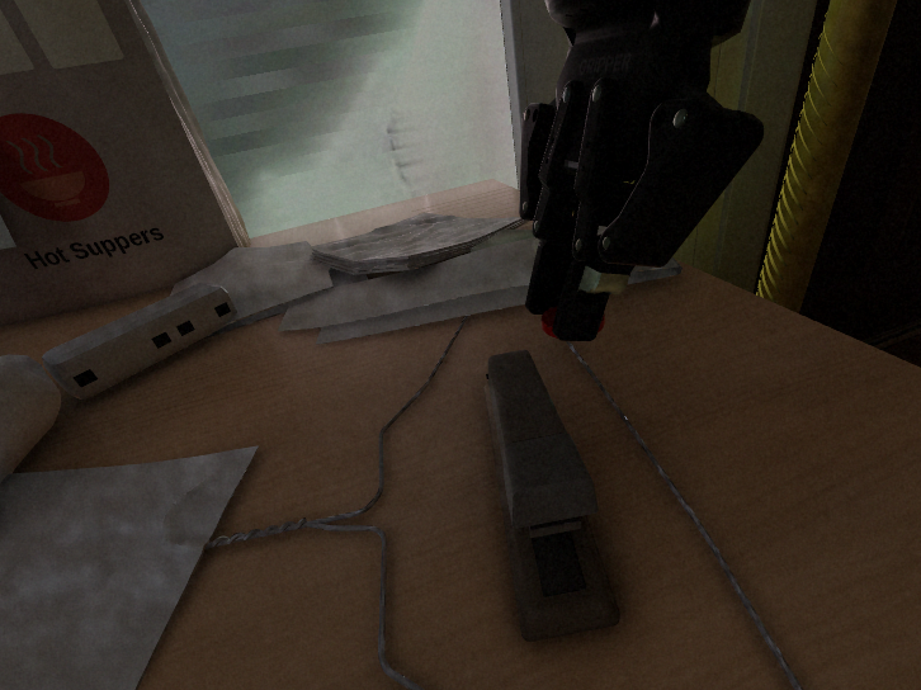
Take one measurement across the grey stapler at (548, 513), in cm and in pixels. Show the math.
Physical size ~ 12.4 cm
Edges: (517, 350), (572, 633)
Size in pixels = sqrt((572 - 517)**2 + (633 - 350)**2) = 288 px
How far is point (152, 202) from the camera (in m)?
0.464
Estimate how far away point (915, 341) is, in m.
1.357
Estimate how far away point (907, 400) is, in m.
0.209
